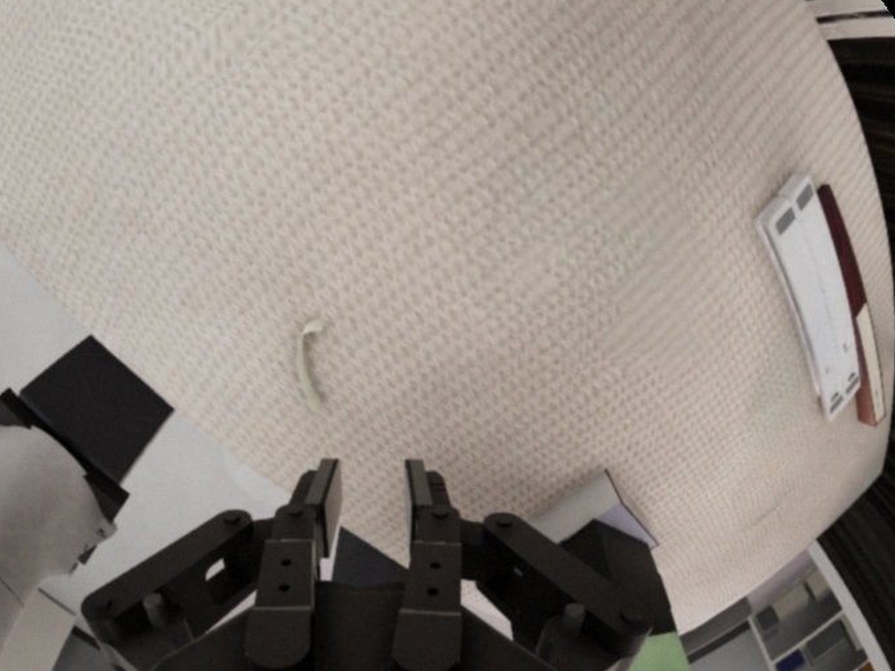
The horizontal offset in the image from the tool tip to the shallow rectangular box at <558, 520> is 144 mm to the right.
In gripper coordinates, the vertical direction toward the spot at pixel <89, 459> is down.
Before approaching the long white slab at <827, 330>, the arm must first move 378 mm to the right and 63 mm up.
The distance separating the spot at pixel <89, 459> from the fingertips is 341 mm.
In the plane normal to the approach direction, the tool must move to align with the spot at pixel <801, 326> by 345 mm to the right and 63 mm up.
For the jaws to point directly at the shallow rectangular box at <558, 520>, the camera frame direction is down.
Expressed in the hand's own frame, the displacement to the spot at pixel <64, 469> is 298 mm to the left, 81 mm down and 133 mm forward.
